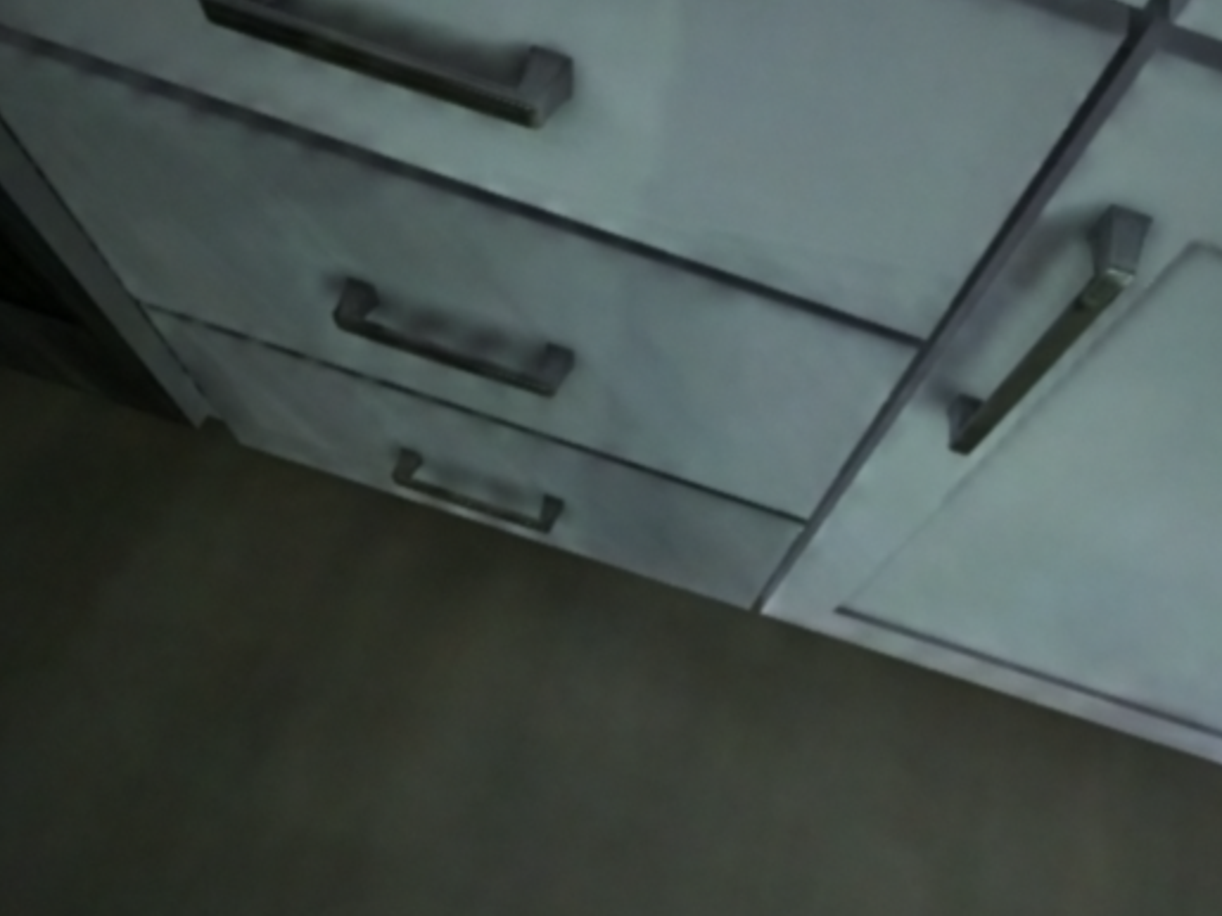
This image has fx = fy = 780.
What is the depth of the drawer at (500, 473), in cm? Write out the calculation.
Physical span ≈ 52.6 cm
Endpoints: (187, 370), (777, 565)
Span in the image = √((777 - 187)² + (565 - 370)²) = 621 px
Depth = focal length × physical span / span in the image = 780 × 52.6 / 621 = 66.1 cm
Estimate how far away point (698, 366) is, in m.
0.47
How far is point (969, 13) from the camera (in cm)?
26.2
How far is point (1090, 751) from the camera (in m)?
0.90
